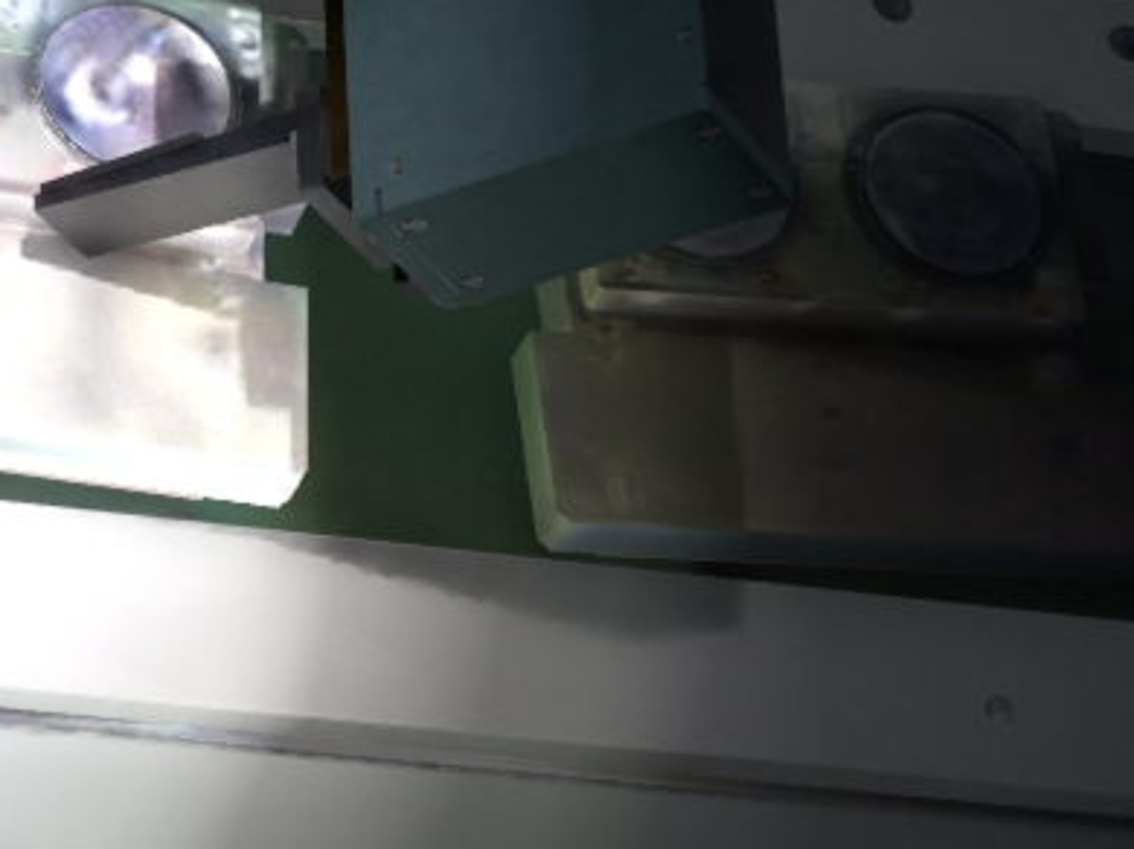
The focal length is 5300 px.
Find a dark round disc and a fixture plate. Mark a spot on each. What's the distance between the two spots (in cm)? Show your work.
Dark round disc: pixel (914, 167), depth ≈ 126.7 cm
Fixture plate: pixel (678, 417), depth ≈ 122.5 cm
Difference across the image ≈ 8.4 cm
Depth difference = 126.7 - 122.5 = 4.2 cm
Straight-line distance = √(difference across the image² + depth difference²) = √(8.4² + 4.2²) = 9.4 cm
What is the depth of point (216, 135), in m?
1.161
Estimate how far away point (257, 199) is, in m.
1.170
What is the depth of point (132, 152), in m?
1.198
